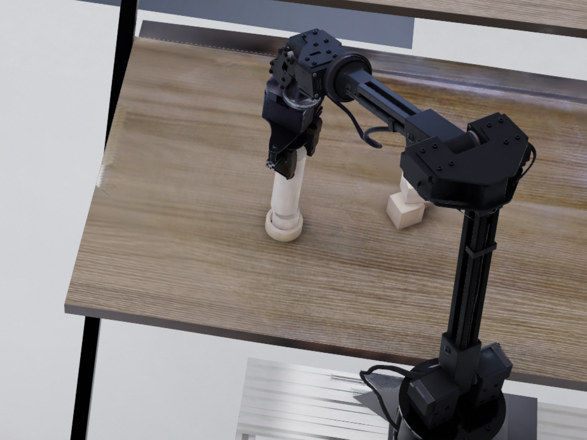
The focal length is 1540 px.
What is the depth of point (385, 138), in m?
1.818
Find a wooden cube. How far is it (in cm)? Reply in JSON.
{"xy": [409, 213], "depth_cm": 171.1}
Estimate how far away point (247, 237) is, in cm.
170.4
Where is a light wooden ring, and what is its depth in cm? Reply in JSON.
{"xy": [291, 233], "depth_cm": 169.5}
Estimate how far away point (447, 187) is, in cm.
126.8
